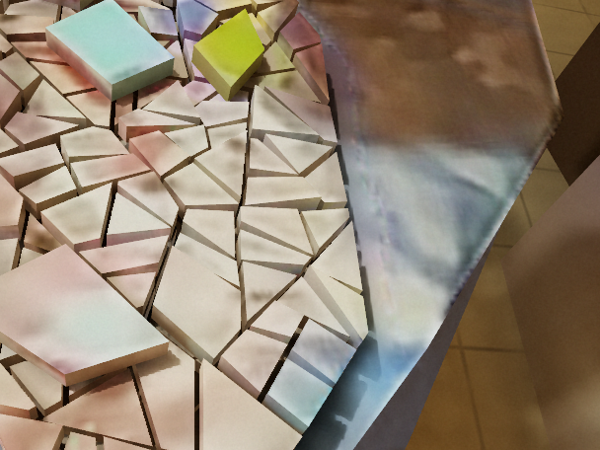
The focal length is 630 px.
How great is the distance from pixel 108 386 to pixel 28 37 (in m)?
0.062

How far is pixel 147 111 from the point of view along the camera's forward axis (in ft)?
0.325

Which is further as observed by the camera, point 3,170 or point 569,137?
point 569,137

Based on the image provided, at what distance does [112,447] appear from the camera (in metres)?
0.070

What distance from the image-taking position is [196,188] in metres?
0.092

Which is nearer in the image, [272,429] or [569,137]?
[272,429]

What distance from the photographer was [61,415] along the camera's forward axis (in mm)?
72

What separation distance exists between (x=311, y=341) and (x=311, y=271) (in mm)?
11

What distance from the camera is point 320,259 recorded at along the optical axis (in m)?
0.091

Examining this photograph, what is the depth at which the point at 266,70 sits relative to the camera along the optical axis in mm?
113

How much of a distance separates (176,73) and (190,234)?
0.034 meters

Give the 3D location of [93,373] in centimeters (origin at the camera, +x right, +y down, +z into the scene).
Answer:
(-2.4, 1.7, 7.4)

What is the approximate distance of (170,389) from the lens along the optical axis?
7.7 centimetres

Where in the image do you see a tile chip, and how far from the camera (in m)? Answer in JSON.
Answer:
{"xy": [19, 308], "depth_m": 0.073}

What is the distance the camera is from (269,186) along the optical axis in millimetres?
95

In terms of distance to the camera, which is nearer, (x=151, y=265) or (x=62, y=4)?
(x=151, y=265)

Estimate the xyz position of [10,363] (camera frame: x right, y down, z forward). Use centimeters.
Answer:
(-3.5, 1.7, 7.5)
